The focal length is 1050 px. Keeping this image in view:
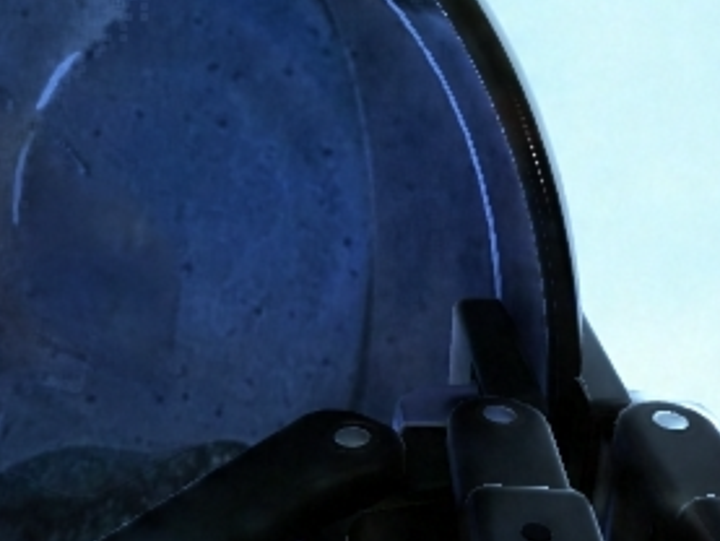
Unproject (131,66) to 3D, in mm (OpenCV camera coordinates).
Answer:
(-46, -41, 208)

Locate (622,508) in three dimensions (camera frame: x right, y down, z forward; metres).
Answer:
(0.032, 0.029, 0.128)

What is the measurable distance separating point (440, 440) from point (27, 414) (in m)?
0.13

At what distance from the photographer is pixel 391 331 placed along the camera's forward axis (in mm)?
200

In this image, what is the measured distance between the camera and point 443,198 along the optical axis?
18.3 cm

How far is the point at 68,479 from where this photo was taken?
23.0 centimetres

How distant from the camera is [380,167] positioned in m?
0.19

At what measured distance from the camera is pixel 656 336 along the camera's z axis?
0.26 meters

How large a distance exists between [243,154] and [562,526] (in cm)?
12.8

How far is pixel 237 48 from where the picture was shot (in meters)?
0.20

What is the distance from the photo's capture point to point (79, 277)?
22.9 centimetres

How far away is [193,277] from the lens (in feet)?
0.73

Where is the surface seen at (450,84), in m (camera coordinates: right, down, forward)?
(0.015, -0.030, 0.168)

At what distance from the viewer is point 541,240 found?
0.14 metres
